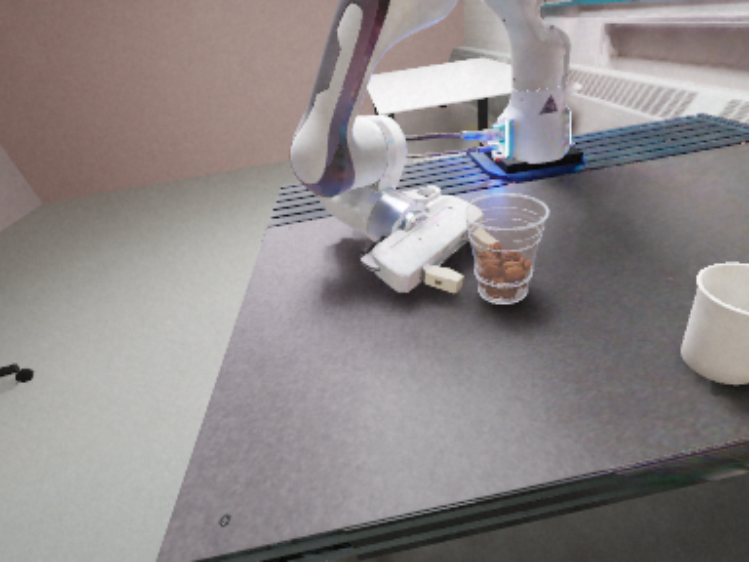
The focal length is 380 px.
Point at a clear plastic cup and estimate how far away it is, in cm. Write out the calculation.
Pixel: (517, 219)
Edge pixels: (483, 298), (511, 193)
Size in the image = √((511 - 483)² + (298 - 193)²) = 109 px
Actual size ≈ 14.1 cm
Depth = focal length × actual size / size in the image = 380 × 14.1 / 109 = 49.2 cm
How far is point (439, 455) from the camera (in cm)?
34.5
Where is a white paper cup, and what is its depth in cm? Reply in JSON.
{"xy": [720, 324], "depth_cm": 34.0}
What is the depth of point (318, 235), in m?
0.73
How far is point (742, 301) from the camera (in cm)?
38.2
